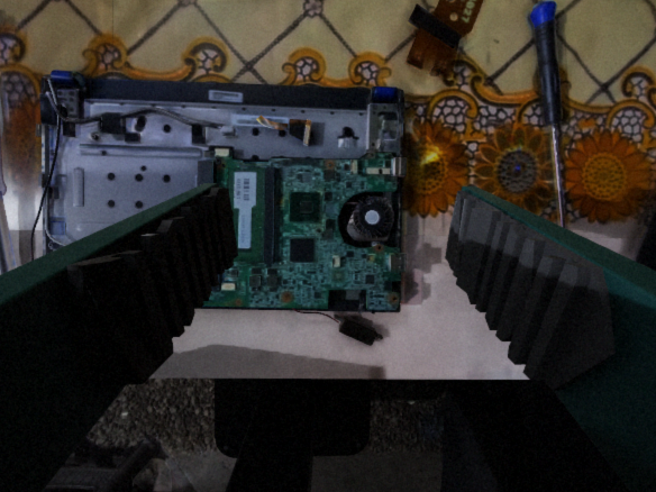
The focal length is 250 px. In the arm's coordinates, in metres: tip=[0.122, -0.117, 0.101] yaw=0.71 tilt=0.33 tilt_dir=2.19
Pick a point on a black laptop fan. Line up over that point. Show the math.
Black laptop fan: pixel (367, 226)
Going straight down, the gripper lands at: (335, 211)
Offset right in the image: about 0.025 m
Offset up in the image: about -0.011 m
Image right, in the arm's axes = (cos(yaw), sin(yaw)) = (cos(0.71), sin(0.71)) = (0.758, 0.652)
Image up, in the arm's axes = (-sin(yaw), cos(yaw)) = (-0.652, 0.758)
Move = offset right * image right + offset up * image up = 0.025 * (0.758, 0.652) + (-0.011) * (-0.652, 0.758) = (0.026, 0.008) m
New position = tip + move = (0.122, -0.117) + (0.026, 0.008) = (0.148, -0.109) m
Length of the move = sqrt(0.026^2 + 0.008^2) = 0.027 m
Lined up before moving (within 0.02 m)? 0.027 >= 0.02, so no
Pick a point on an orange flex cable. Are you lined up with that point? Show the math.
Orange flex cable: pixel (437, 27)
Going straight down, the gripper lands at: (335, 211)
Offset right in the image: about 0.081 m
Offset up in the image: about 0.148 m
Image right, in the arm's axes = (cos(yaw), sin(yaw)) = (cos(0.71), sin(0.71)) = (0.758, 0.652)
Image up, in the arm's axes = (-sin(yaw), cos(yaw)) = (-0.652, 0.758)
Move = offset right * image right + offset up * image up = 0.081 * (0.758, 0.652) + 0.148 * (-0.652, 0.758) = (-0.035, 0.165) m
New position = tip + move = (0.122, -0.117) + (-0.035, 0.165) = (0.087, 0.048) m
Length of the move = sqrt((-0.035)^2 + 0.165^2) = 0.169 m
Lined up (within 0.02 m)? 0.169 >= 0.02, so no
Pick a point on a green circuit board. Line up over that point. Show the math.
Green circuit board: pixel (279, 202)
Going straight down, the gripper lands at: (335, 211)
Offset right in the image: about -0.042 m
Offset up in the image: about 0.006 m
Image right, in the arm's axes = (cos(yaw), sin(yaw)) = (cos(0.71), sin(0.71)) = (0.758, 0.652)
Image up, in the arm's axes = (-sin(yaw), cos(yaw)) = (-0.652, 0.758)
Move = offset right * image right + offset up * image up = -0.042 * (0.758, 0.652) + 0.006 * (-0.652, 0.758) = (-0.036, -0.023) m
New position = tip + move = (0.122, -0.117) + (-0.036, -0.023) = (0.086, -0.140) m
Length of the move = sqrt((-0.036)^2 + (-0.023)^2) = 0.043 m
Lined up before moving (within 0.02 m)? 0.043 >= 0.02, so no
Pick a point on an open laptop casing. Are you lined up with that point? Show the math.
Open laptop casing: pixel (121, 129)
Going straight down, the gripper lands at: (335, 211)
Offset right in the image: about -0.158 m
Offset up in the image: about 0.058 m
Image right, in the arm's axes = (cos(yaw), sin(yaw)) = (cos(0.71), sin(0.71)) = (0.758, 0.652)
Image up, in the arm's axes = (-sin(yaw), cos(yaw)) = (-0.652, 0.758)
Move = offset right * image right + offset up * image up = -0.158 * (0.758, 0.652) + 0.058 * (-0.652, 0.758) = (-0.158, -0.059) m
New position = tip + move = (0.122, -0.117) + (-0.158, -0.059) = (-0.036, -0.176) m
Length of the move = sqrt((-0.158)^2 + (-0.059)^2) = 0.169 m
Lined up (within 0.02 m)? 0.169 >= 0.02, so no
